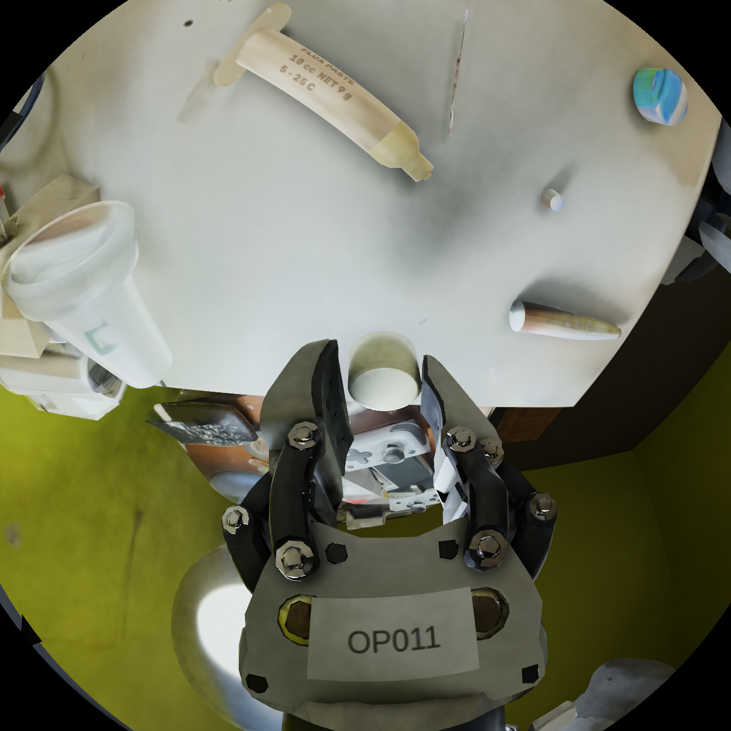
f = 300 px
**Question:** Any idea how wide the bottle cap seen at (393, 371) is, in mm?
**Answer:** roughly 29 millimetres

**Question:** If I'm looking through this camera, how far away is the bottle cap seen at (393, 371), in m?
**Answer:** roughly 0.114 metres

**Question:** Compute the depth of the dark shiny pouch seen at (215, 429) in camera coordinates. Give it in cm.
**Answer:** roughly 23.2 centimetres

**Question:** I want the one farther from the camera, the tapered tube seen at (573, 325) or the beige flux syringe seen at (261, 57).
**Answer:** the tapered tube

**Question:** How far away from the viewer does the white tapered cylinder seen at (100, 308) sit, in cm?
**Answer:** roughly 6.8 centimetres

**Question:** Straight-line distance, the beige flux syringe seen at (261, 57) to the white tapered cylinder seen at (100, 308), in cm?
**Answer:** roughly 9.7 centimetres

